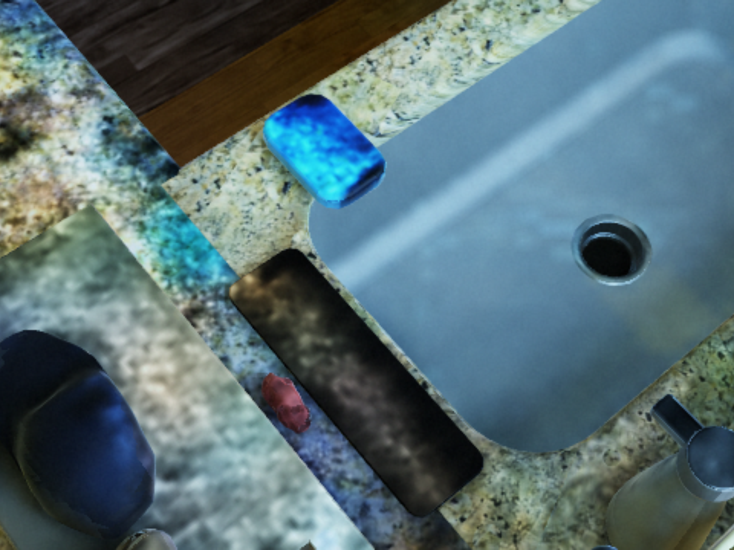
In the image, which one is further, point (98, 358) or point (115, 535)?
point (98, 358)

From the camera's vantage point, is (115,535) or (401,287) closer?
(115,535)

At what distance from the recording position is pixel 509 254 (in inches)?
54.72

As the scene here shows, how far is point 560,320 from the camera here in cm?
134.8

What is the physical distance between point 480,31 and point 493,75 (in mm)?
84

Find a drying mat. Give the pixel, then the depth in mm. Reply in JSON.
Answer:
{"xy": [393, 404], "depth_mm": 1015}

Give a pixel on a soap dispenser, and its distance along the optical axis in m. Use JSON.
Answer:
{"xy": [661, 501], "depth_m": 0.858}

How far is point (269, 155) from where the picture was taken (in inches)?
45.29

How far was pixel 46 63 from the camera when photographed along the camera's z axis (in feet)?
3.93

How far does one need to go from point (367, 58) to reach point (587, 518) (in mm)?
560

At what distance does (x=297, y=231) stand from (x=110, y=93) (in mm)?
266

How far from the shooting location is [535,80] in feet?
4.54

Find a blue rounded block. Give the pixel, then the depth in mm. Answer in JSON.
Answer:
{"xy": [306, 138], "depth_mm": 1133}

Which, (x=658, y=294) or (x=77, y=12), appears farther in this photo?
(x=77, y=12)

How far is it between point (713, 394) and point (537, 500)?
0.21m

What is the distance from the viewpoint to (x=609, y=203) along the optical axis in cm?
143.1

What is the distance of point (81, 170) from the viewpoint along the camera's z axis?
1.13 meters

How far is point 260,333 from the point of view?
1.04m

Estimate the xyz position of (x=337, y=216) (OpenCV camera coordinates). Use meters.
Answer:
(-0.035, -0.070, 1.284)

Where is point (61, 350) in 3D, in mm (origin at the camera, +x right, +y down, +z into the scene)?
(-271, 67, 974)
